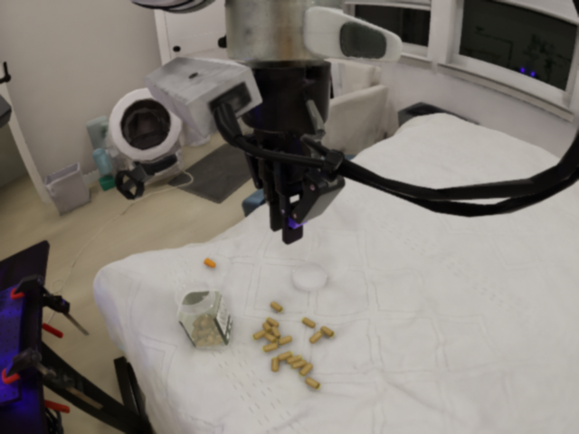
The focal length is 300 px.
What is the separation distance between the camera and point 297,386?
416 mm

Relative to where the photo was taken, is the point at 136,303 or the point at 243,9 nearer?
the point at 243,9

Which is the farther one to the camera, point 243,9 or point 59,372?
point 59,372

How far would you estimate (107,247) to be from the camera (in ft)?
5.477

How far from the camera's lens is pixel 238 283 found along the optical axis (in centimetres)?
58.0

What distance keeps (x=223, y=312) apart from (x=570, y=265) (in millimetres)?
817

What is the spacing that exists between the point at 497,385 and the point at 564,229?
0.542 metres

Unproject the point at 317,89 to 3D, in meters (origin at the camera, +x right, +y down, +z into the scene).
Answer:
(0.021, -0.092, 0.201)

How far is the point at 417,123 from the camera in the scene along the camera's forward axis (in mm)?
1214

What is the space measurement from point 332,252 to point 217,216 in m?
1.375

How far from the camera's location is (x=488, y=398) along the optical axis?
13.27 inches

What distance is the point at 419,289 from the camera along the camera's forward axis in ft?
1.725

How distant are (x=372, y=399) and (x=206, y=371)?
0.881 feet

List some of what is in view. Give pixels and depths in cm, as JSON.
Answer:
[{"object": "clear jar", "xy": [200, 305], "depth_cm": 42.6}, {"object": "white jar lid", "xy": [313, 279], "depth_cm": 56.6}]

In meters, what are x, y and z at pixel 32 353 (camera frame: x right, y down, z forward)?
(-0.429, 0.227, 0.324)

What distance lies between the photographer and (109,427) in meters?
0.831

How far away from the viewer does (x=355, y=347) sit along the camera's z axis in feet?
1.453

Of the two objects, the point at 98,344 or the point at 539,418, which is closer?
the point at 539,418
